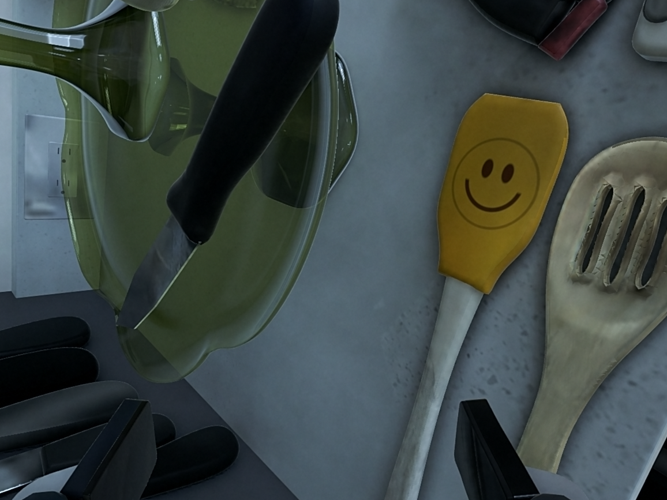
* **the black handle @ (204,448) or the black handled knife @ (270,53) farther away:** the black handle
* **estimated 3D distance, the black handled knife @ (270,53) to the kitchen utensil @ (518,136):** 130 mm
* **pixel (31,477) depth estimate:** 342 mm
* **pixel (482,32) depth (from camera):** 255 mm
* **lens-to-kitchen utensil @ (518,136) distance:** 234 mm
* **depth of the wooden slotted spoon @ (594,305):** 218 mm
